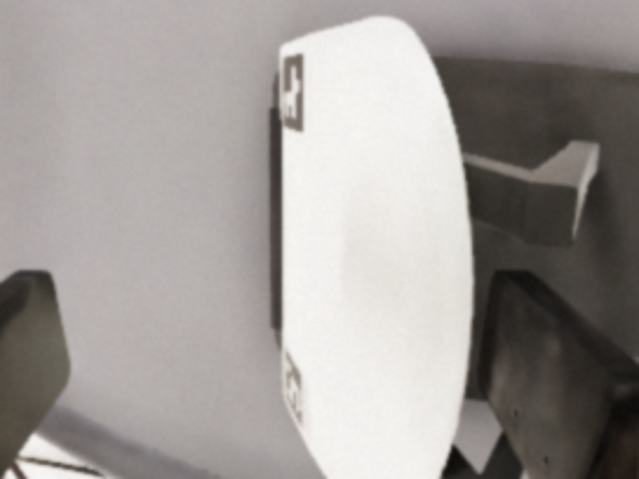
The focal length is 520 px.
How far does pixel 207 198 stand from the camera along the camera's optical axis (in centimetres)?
17.8

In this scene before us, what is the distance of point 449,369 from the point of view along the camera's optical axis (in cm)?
7.9

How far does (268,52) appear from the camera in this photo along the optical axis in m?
0.155

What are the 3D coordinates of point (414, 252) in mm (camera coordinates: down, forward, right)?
(2, 84, 16)

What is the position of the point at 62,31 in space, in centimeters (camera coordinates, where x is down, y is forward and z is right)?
(-8.8, 18.7, -10.8)

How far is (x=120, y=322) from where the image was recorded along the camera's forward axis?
214mm

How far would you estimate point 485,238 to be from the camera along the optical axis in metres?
0.140

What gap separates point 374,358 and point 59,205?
17.4cm

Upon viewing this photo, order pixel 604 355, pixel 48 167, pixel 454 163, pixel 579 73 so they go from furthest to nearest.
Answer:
pixel 48 167 > pixel 579 73 > pixel 454 163 > pixel 604 355

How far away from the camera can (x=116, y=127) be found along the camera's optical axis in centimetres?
18.7

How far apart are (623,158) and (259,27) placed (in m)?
0.115

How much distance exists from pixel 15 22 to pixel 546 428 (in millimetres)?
254

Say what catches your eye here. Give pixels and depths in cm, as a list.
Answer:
- white semi-oval board (384, 137): 9.0 cm

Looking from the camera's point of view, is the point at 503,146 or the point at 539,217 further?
the point at 503,146

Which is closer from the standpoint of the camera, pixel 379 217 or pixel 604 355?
pixel 604 355

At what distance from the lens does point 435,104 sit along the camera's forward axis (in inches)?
3.01

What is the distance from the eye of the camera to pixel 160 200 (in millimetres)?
187

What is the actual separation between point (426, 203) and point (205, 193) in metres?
0.114
